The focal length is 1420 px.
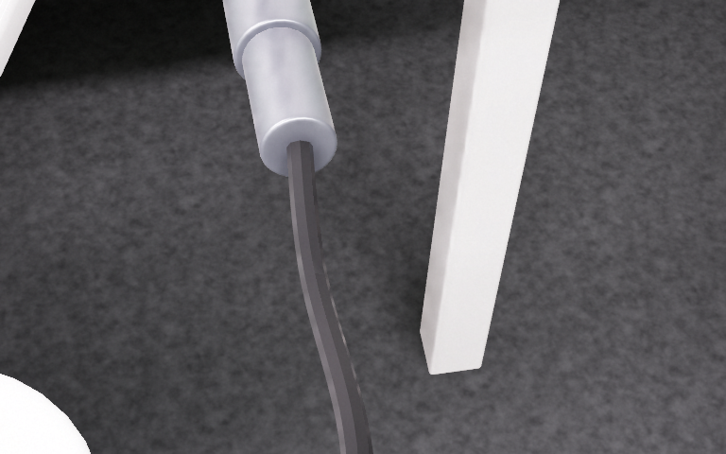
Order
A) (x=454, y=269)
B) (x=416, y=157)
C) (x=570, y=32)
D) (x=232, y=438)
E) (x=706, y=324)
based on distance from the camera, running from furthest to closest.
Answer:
(x=570, y=32) > (x=416, y=157) > (x=706, y=324) > (x=232, y=438) > (x=454, y=269)

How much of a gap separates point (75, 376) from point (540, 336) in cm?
38.5

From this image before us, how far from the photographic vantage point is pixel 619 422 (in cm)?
114.6

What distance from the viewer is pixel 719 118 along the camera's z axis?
132.6 centimetres

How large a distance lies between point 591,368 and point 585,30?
0.373 meters

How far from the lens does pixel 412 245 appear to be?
4.053ft

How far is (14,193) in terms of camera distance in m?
1.252

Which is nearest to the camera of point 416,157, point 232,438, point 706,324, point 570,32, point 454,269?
point 454,269

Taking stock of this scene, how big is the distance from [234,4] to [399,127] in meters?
0.957

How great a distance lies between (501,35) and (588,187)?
1.563ft

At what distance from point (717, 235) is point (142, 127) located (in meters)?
0.526

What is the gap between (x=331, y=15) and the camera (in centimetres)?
138.2

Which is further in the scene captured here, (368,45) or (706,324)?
(368,45)

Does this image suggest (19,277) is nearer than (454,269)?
No

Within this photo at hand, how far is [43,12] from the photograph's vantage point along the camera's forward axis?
1.372m

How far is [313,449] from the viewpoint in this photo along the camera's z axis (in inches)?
44.24

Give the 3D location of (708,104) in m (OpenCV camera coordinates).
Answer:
(0.325, -0.115, 1.336)

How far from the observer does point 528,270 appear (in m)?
1.225

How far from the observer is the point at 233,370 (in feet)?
3.809

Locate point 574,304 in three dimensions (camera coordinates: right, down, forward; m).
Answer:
(0.180, 0.066, 1.208)

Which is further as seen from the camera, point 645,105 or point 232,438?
point 645,105

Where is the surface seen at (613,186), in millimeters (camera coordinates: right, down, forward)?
(226, -36, 1278)

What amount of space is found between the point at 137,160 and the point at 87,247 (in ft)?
0.329
